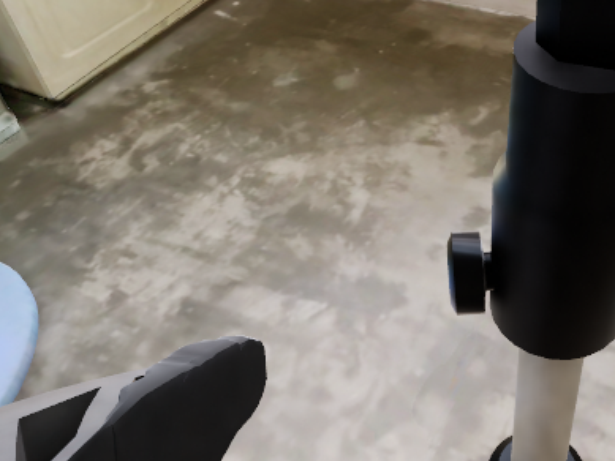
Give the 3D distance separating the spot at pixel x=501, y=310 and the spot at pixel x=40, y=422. 0.19 m
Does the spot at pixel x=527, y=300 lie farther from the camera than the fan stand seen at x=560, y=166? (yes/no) yes
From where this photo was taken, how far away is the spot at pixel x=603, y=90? 0.18 m
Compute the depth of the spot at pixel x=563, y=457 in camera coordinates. 0.34 m
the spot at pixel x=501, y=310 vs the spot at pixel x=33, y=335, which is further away the spot at pixel x=33, y=335
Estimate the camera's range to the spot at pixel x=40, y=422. 0.10 m
